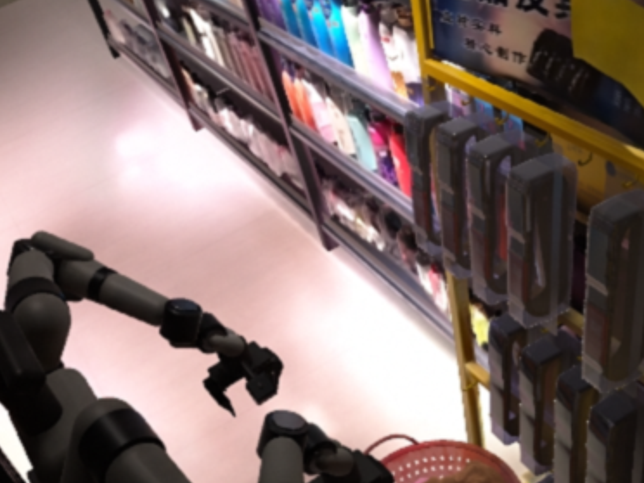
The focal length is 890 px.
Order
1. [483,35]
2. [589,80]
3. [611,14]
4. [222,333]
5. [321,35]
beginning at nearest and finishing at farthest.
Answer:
[611,14], [589,80], [483,35], [222,333], [321,35]

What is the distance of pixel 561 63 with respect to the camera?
116.4 cm

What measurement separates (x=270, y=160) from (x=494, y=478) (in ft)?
5.477

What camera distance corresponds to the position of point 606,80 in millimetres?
1102

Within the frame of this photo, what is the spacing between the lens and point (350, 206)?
265.4 centimetres

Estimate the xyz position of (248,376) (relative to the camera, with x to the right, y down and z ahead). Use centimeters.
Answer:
(-12.7, 23.4, 154.4)

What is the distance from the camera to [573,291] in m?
1.546

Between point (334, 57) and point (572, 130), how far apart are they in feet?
3.553

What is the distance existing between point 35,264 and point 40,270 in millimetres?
34

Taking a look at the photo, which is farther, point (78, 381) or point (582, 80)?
point (78, 381)

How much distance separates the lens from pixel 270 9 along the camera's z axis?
90.52 inches

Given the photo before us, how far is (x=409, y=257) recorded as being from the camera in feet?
8.055

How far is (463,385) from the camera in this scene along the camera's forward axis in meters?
1.753

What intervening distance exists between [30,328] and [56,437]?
0.596 ft

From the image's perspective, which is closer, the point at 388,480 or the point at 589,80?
the point at 589,80

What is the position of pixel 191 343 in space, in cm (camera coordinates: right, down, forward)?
(-22.1, 17.2, 150.7)

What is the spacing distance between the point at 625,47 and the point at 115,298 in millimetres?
907

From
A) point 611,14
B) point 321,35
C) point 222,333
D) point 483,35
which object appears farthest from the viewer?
point 321,35

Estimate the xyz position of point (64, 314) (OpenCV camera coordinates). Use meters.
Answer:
(-0.376, 0.106, 1.305)

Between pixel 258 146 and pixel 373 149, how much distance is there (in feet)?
3.358

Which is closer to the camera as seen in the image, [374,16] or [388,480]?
[388,480]

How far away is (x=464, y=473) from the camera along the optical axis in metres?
1.661

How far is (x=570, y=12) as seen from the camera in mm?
1126
